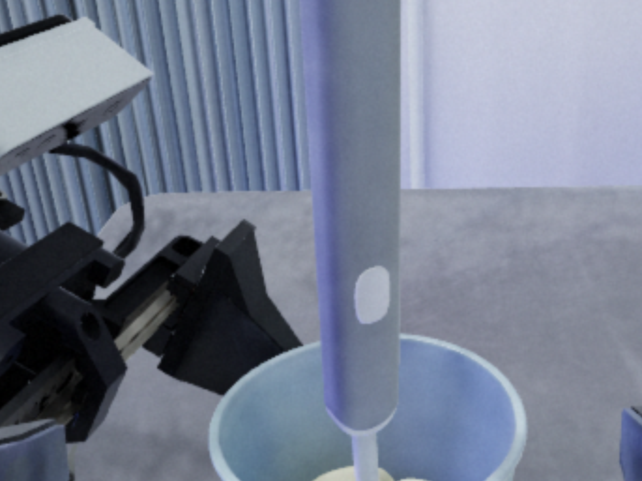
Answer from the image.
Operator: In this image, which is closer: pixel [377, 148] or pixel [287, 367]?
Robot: pixel [377, 148]
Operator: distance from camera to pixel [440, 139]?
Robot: ~131.1 centimetres
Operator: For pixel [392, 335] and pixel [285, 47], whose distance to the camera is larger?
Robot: pixel [285, 47]
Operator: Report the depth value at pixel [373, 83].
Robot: ~15.8 centimetres
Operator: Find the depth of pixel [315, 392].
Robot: ~25.5 centimetres
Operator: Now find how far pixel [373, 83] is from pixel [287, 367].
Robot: ~11.4 centimetres
